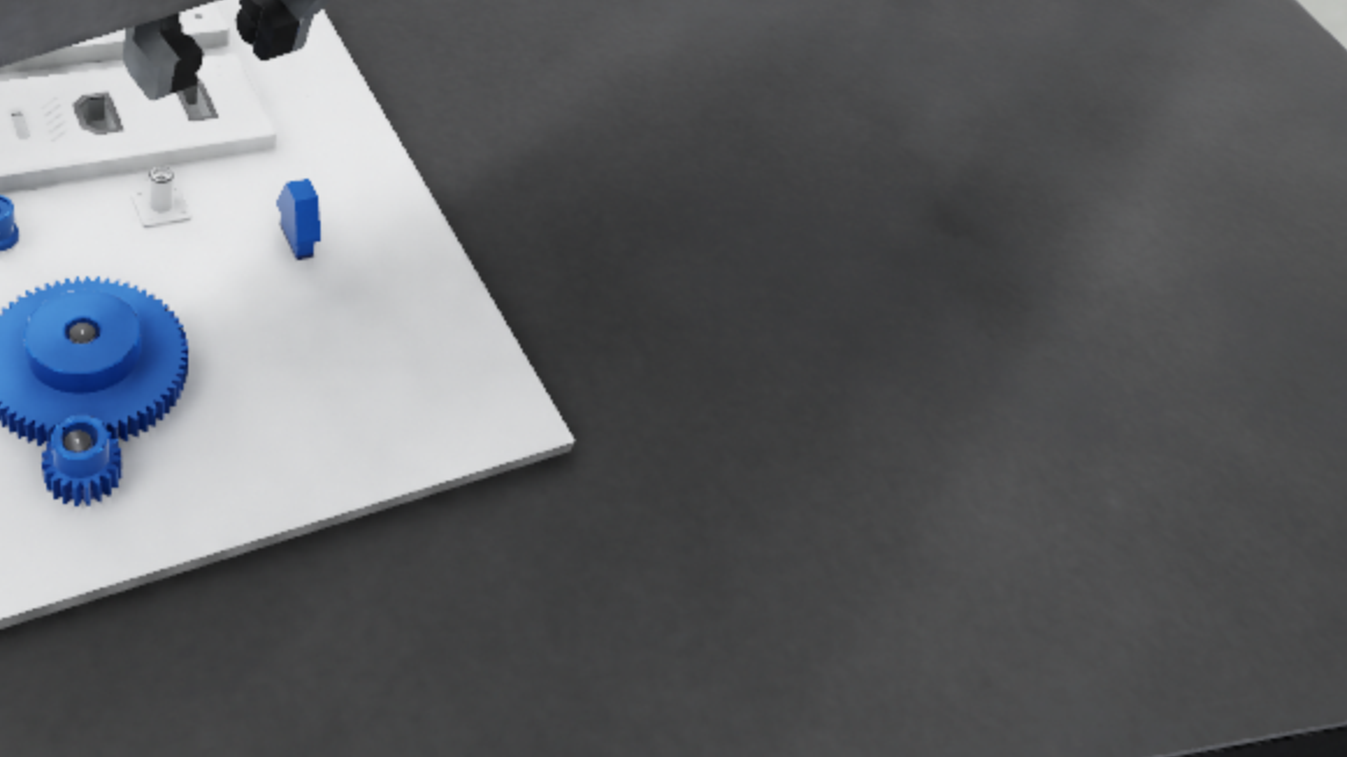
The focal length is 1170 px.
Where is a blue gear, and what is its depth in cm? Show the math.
Pixel: (61, 472)
Opposite edges: (82, 416), (82, 499)
Size in the image = 499 − 416 = 83 px
Actual size ≈ 2.5 cm
Distance = focal length × actual size / size in the image = 1170 × 2.5 / 83 = 35.2 cm
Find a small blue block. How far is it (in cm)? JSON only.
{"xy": [291, 200], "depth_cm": 40.9}
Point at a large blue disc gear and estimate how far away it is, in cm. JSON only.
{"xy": [42, 363], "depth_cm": 34.8}
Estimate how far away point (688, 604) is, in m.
0.374
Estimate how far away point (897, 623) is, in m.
0.386
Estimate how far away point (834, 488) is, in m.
0.418
